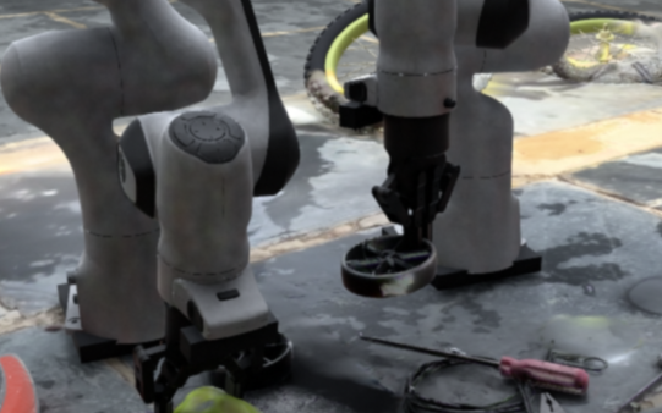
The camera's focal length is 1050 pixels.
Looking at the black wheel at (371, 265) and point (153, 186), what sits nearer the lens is point (153, 186).
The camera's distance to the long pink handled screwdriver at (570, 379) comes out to 120 centimeters.
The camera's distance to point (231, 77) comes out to 109 centimeters.
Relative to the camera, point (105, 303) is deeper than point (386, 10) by 24 centimeters.
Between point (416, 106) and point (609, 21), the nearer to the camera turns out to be point (416, 106).
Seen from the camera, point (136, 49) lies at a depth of 124 centimeters.
